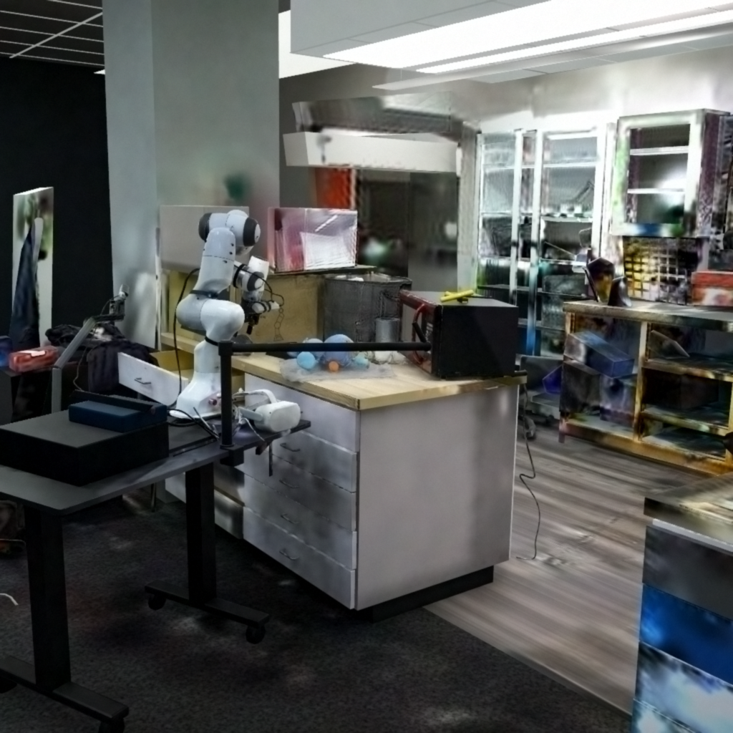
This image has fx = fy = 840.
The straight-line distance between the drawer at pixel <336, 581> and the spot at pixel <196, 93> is 246 cm.
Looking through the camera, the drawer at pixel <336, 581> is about 304 cm away.
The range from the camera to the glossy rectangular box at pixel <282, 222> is 370 cm.
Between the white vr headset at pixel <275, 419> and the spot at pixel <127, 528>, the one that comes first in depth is the white vr headset at pixel <275, 419>.
